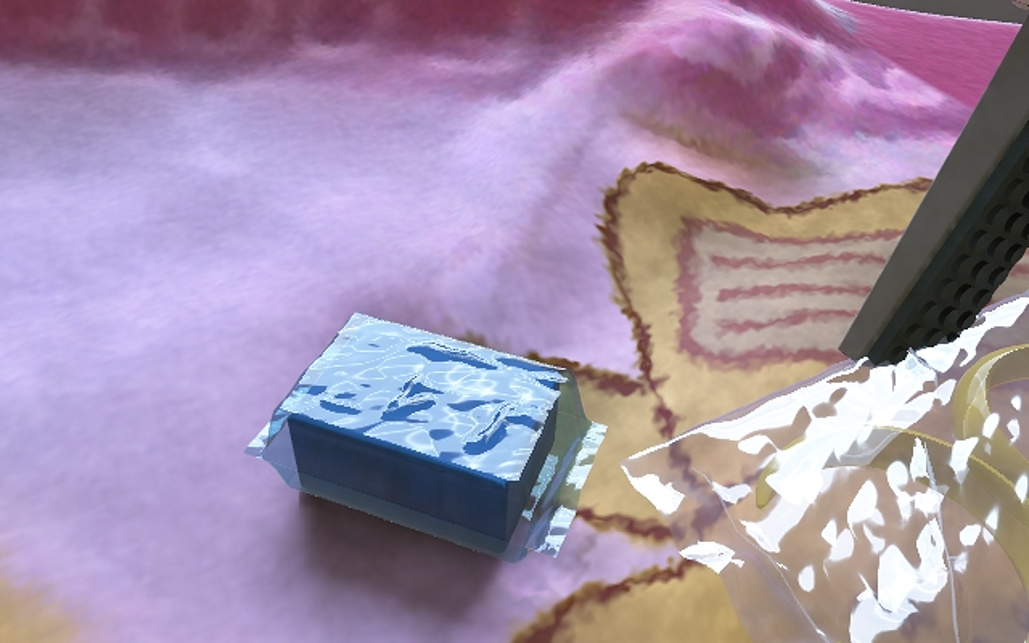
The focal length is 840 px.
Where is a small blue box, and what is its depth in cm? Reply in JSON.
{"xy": [520, 452], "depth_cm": 13.6}
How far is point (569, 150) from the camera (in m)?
0.25
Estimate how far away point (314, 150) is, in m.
0.25
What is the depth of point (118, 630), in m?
0.13
